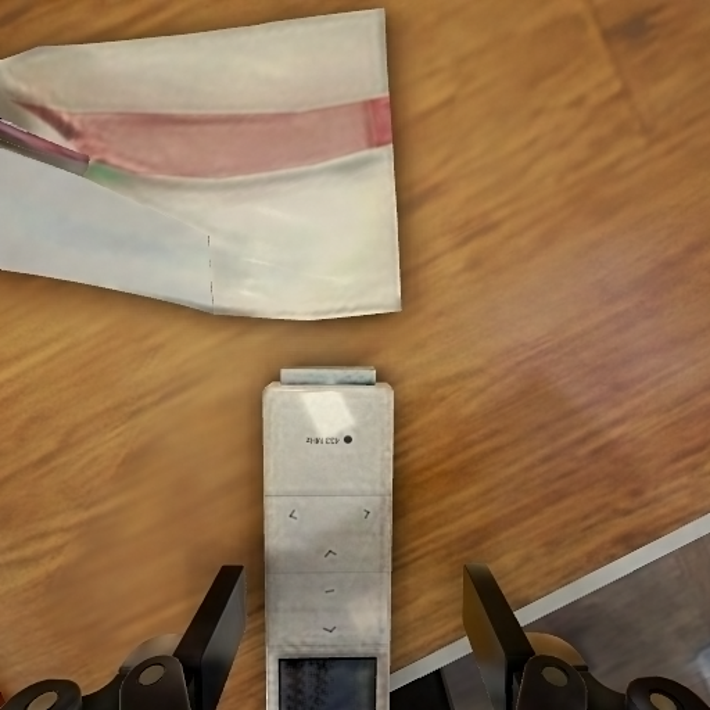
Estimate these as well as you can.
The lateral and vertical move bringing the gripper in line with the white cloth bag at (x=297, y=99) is 2 cm left and 16 cm up.
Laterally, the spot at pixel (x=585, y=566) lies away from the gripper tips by 9 cm right.
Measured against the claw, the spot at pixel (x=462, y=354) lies right.
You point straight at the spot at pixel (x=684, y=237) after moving 12 cm right and 12 cm up.
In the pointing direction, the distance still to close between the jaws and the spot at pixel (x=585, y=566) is 2 cm.
